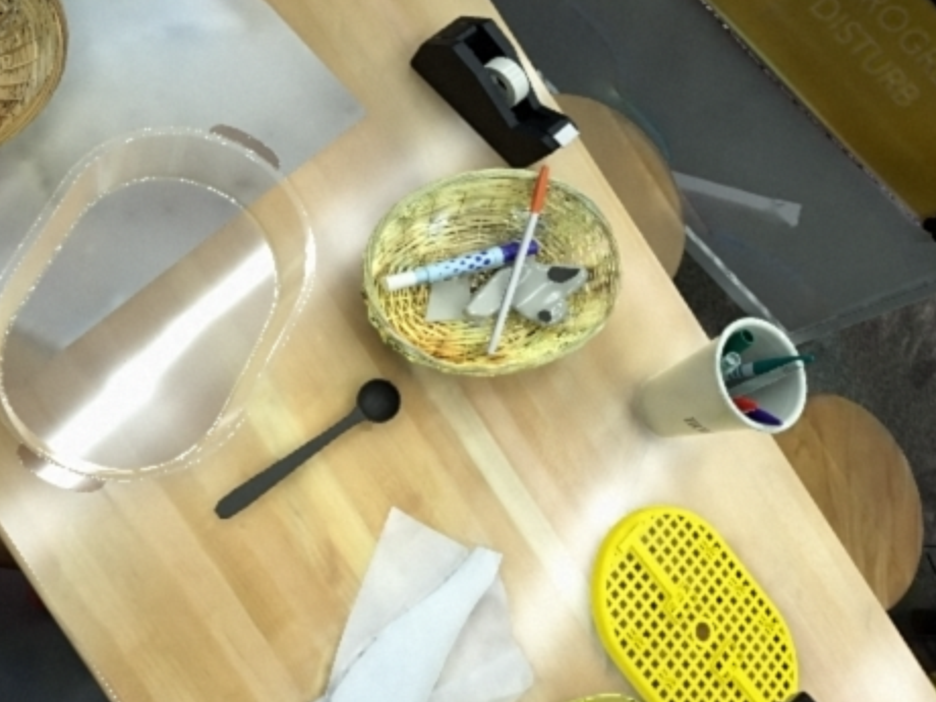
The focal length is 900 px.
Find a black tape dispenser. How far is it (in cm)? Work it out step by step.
Pixel: (456, 68)
Opposite edges: (440, 30), (555, 150)
Apparent span = √((555 − 440)² + (150 − 30)²) = 166 px
Real span ≈ 14.5 cm
Distance = focal length × real span ÷ apparent span = 900 × 14.5 ÷ 166 = 78.6 cm
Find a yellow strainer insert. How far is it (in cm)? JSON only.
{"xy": [629, 528], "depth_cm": 76.5}
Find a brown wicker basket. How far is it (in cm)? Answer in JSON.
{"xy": [51, 35], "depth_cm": 62.9}
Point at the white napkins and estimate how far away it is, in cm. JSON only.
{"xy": [424, 672], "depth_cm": 66.2}
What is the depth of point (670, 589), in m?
0.761
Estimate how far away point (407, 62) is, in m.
0.814
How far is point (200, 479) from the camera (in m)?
0.644
